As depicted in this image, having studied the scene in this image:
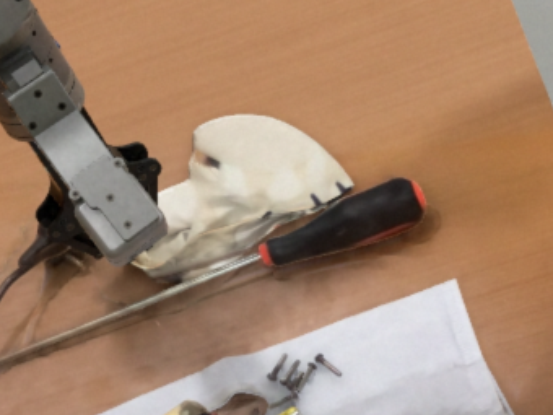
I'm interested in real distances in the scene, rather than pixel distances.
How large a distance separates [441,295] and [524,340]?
0.067 m

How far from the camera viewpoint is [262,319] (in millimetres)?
914

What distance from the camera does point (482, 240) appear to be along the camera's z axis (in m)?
0.896

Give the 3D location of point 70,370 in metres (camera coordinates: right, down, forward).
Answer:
(-0.143, 0.113, 0.940)

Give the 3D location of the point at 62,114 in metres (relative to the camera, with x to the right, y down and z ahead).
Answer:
(-0.128, -0.056, 0.811)

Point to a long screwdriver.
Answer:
(370, 217)

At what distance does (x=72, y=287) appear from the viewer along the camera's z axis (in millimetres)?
991

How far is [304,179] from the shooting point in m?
0.974

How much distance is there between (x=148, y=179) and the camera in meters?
0.932

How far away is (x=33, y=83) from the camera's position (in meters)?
0.796

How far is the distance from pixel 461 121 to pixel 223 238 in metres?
0.191

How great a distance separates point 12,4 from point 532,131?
37.6 centimetres

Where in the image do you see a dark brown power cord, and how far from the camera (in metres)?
(34, 253), 0.973 metres

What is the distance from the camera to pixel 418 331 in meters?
0.864

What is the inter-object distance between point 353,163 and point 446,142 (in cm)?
6.9

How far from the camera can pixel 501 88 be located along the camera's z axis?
38.51 inches
